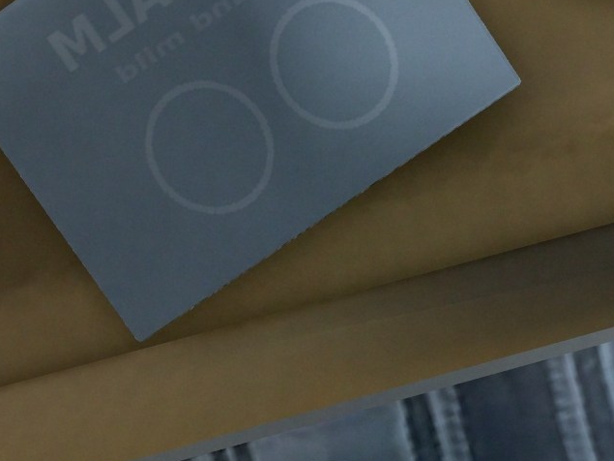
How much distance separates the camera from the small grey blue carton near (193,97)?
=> 10.6 cm.
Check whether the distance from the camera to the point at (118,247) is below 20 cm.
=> Yes.
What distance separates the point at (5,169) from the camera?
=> 12.9 cm.
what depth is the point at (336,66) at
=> 10.5 cm.
